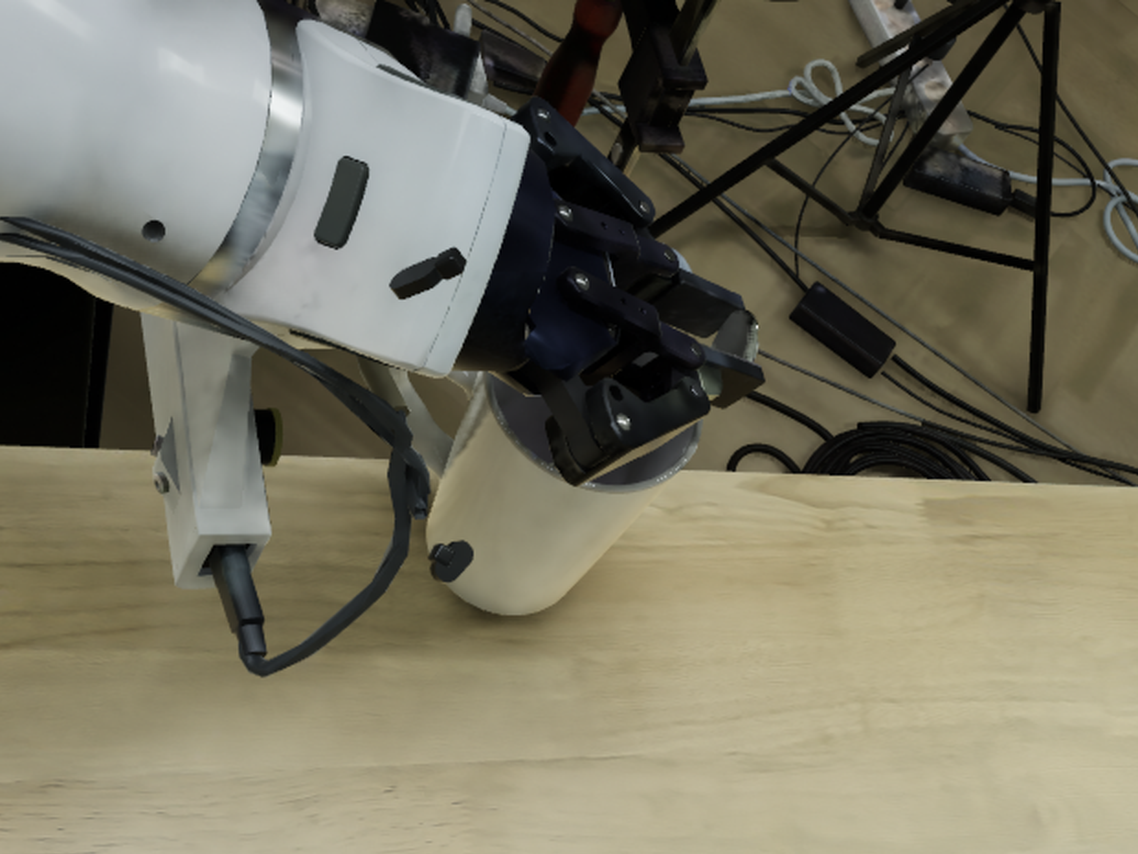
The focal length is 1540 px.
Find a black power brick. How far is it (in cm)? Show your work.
Pixel: (819, 322)
Opposite edges: (802, 299), (885, 361)
Size in the image = √((885 - 802)² + (361 - 299)²) = 104 px
Real size ≈ 11.4 cm
Depth = focal length × real size / size in the image = 1540 × 11.4 / 104 = 168.8 cm
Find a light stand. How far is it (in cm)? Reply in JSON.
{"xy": [874, 202], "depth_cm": 174.6}
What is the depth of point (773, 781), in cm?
66.2
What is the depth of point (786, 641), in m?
0.698
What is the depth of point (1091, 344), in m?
1.871
